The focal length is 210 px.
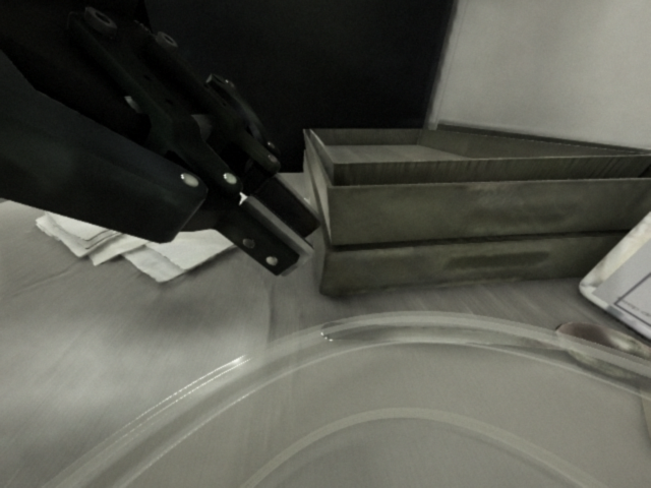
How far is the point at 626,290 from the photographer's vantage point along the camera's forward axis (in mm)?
150

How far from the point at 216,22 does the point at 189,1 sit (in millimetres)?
47

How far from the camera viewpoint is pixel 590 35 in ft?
0.783

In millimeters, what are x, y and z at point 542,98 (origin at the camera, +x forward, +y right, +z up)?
(288, 298, 200)

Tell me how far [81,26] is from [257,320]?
152 millimetres

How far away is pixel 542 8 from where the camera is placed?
0.930 ft

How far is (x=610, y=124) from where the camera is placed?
0.743 ft

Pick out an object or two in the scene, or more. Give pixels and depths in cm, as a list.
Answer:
- grey wooden tray (568, 203): 15.7 cm

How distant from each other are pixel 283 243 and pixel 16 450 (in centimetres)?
15.1

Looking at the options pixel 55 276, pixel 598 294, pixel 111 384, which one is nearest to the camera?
pixel 111 384

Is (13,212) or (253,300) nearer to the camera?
(253,300)

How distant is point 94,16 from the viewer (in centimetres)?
6.2

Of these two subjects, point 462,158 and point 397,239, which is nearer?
point 397,239

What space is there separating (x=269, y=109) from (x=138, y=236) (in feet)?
1.721

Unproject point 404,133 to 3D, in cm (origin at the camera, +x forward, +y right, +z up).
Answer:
(51.3, 19.2, 26.9)

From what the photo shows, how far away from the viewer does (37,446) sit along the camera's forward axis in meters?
0.095

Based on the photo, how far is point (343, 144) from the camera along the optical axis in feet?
1.675

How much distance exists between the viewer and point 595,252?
18.3cm
